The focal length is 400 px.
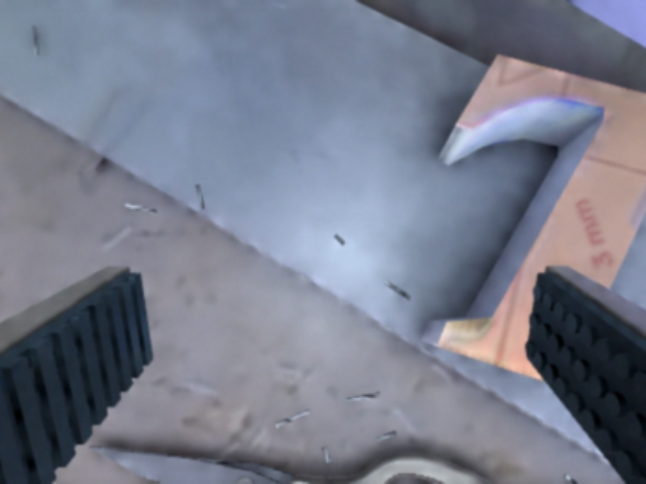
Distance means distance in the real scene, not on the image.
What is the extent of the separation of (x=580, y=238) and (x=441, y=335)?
0.209 ft

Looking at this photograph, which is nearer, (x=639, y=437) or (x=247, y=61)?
(x=639, y=437)

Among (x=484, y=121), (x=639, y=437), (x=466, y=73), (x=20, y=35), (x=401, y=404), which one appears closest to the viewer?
(x=639, y=437)

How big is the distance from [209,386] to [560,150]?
0.199 m

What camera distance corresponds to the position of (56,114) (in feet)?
0.709

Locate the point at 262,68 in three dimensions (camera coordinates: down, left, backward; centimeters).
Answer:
(-9.0, 3.1, -21.2)

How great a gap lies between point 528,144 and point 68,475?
0.262 m

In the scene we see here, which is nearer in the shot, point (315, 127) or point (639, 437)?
point (639, 437)

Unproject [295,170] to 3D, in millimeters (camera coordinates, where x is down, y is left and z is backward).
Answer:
(-35, 13, -200)

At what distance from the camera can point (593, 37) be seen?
0.204m

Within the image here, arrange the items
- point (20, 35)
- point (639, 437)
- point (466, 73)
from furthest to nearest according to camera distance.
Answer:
point (20, 35) > point (466, 73) > point (639, 437)

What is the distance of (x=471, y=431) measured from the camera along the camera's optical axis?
0.175 metres

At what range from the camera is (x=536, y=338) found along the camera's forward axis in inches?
3.04

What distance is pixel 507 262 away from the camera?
167 mm

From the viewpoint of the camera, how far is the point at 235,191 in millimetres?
201

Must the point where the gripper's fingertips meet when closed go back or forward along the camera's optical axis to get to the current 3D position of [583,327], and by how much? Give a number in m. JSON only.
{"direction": "back", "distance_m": 0.034}

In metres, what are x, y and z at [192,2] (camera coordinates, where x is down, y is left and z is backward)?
(-0.129, 0.070, -0.222)

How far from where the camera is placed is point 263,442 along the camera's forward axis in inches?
7.15

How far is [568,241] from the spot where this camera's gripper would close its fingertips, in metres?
0.103

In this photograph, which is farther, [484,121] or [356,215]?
[356,215]

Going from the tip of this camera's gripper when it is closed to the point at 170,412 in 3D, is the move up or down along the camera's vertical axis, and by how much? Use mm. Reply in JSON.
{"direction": "down", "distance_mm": 66}

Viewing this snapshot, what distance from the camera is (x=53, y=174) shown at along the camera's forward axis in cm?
21.4

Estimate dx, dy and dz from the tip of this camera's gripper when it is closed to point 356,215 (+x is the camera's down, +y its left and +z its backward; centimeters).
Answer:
(-2.4, -1.2, -10.0)

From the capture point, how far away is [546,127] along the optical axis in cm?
17.9

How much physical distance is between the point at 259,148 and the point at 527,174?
131 mm

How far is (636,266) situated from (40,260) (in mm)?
283

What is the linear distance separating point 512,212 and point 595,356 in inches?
5.55
